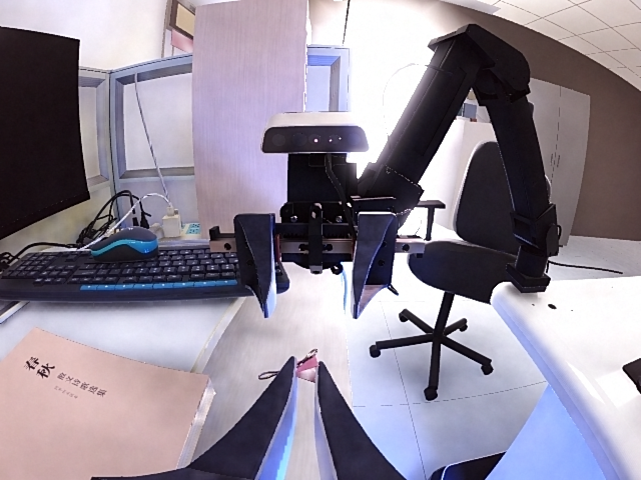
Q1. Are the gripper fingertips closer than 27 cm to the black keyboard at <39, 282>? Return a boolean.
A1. false

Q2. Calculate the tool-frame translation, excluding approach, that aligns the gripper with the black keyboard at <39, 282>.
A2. left: 35.8 cm, then down: 5.8 cm

